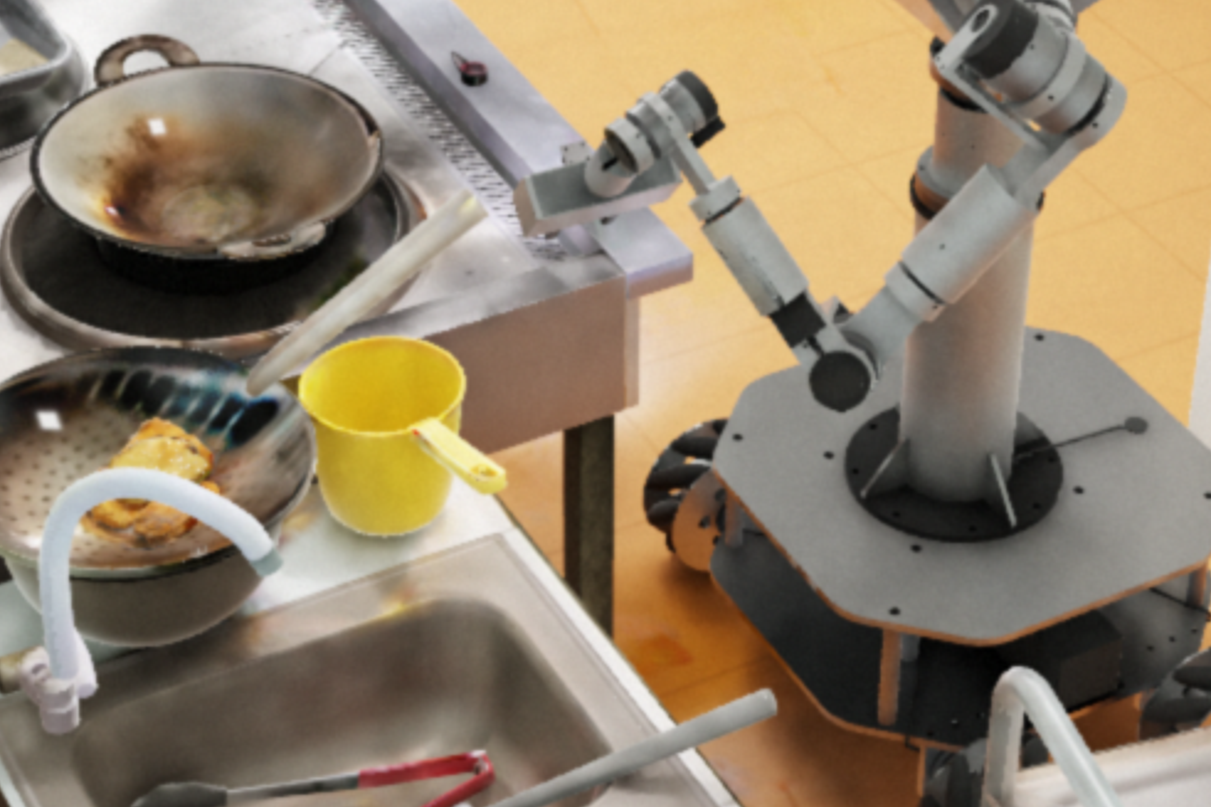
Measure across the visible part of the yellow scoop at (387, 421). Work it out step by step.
Physical span ≈ 18.0 cm
Edges: (354, 340), (429, 523)
Span in the image = √((429 − 354)² + (523 − 340)²) = 198 px
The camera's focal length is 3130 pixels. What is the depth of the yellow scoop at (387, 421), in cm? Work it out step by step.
Depth = focal length × physical span / span in the image = 3130 × 18.0 / 198 = 284.5 cm
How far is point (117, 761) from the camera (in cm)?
264.1
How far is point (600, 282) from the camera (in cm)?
300.9
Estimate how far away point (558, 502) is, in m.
3.97
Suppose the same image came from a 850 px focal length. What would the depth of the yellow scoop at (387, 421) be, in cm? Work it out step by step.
Depth = focal length × physical span / span in the image = 850 × 18.0 / 198 = 77.3 cm
